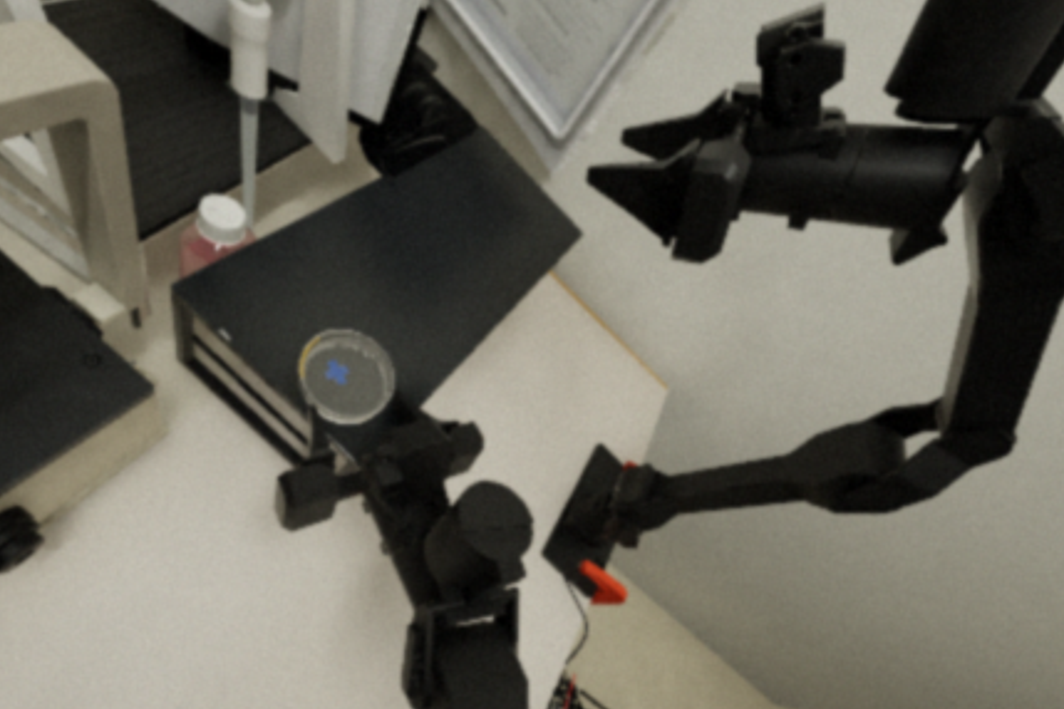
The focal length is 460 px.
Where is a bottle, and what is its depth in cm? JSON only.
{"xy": [212, 229], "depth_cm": 43.3}
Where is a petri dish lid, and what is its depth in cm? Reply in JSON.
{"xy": [368, 385], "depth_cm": 45.0}
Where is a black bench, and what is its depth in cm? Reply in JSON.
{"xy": [482, 209], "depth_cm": 66.4}
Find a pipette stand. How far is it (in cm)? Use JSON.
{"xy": [316, 102], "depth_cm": 51.1}
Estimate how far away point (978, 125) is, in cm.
24.7
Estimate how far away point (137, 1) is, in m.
0.51
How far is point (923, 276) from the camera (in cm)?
66.7
